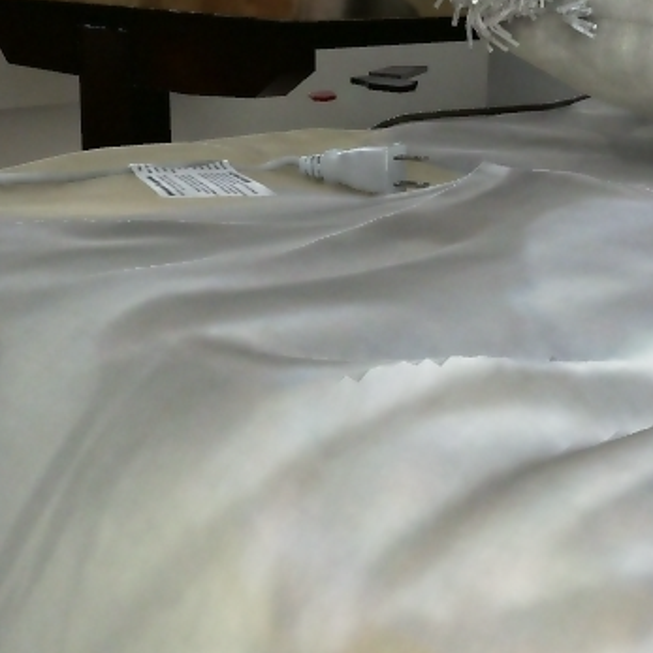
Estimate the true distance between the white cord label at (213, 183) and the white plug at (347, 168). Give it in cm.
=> 6.7 centimetres
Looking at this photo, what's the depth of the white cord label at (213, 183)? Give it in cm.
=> Estimated at 51.9 centimetres.
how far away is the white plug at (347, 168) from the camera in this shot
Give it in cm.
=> It's about 54.0 centimetres away.
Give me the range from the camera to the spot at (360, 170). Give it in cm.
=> Approximately 53.6 centimetres.
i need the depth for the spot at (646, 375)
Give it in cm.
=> 28.0 centimetres from the camera.
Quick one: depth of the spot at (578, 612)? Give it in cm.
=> Close to 20.2 centimetres.
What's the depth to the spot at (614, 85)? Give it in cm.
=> The camera is 59.8 centimetres from the spot at (614, 85).
